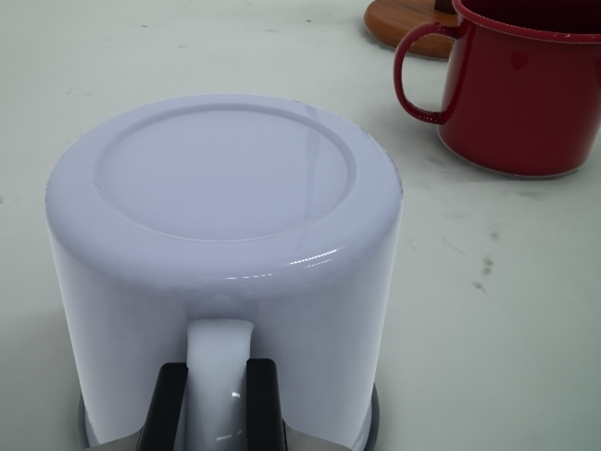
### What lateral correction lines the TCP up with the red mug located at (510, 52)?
For the red mug located at (510, 52): 144 mm right.

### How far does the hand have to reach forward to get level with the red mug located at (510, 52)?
Estimated 205 mm.

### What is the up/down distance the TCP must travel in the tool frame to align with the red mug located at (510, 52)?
It's 79 mm up.

